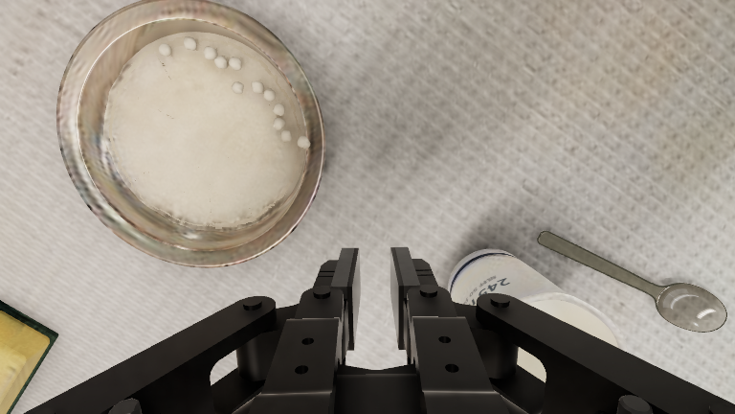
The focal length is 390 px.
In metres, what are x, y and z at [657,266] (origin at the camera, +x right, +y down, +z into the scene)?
(0.189, 0.039, 0.254)

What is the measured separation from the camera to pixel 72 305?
26.6 cm

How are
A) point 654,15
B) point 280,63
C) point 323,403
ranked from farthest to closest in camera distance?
1. point 654,15
2. point 280,63
3. point 323,403

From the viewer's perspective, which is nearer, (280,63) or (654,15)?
(280,63)

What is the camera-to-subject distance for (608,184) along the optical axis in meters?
0.241

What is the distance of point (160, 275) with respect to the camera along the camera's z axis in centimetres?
25.9

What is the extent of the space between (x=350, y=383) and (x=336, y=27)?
198 millimetres

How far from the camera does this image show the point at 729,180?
0.785 feet

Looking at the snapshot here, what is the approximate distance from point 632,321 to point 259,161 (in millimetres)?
264

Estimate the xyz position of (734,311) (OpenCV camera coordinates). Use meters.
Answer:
(0.246, 0.070, 0.262)

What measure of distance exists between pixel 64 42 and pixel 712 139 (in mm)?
383

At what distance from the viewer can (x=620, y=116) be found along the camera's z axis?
230 mm

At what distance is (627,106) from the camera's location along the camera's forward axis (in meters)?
0.229

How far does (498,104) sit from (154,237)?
0.208 m

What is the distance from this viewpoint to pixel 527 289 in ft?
0.612

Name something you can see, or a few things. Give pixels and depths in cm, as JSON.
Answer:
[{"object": "spoon", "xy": [698, 306], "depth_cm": 25.8}, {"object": "steel bowl", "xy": [131, 35], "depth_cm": 19.0}]

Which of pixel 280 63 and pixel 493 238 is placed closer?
pixel 280 63

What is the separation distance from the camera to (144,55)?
0.204 metres
